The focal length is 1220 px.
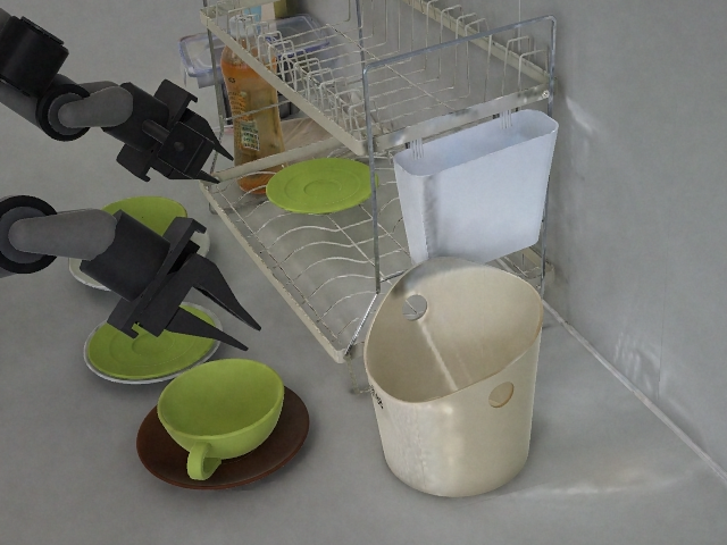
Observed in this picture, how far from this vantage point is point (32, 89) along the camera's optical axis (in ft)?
3.790

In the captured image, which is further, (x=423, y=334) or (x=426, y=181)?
(x=423, y=334)

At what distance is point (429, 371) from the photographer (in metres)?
1.101

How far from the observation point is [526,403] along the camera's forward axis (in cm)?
99.3

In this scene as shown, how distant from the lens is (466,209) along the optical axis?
3.413 ft

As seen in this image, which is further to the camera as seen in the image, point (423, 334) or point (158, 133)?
point (158, 133)

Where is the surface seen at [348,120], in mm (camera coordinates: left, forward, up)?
(20, 1562, 194)

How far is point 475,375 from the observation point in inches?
43.35

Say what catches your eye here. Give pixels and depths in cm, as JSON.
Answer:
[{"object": "cream bucket", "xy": [449, 383], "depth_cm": 111.0}, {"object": "green cup", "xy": [233, 419], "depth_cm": 109.9}, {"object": "white cutlery holder", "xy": [478, 220], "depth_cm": 105.5}, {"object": "green saucer", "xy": [341, 191], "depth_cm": 136.3}]

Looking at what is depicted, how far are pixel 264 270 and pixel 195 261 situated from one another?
0.316 metres

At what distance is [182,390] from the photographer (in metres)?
1.093

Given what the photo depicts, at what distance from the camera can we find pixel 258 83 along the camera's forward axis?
141.0cm

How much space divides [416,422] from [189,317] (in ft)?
0.655

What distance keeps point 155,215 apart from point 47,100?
0.805 ft

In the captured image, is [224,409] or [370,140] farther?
[224,409]

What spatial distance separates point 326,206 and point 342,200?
0.067ft

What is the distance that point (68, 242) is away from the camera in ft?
2.935

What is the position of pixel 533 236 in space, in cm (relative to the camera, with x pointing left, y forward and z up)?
(-15.3, 110.1, 3.2)
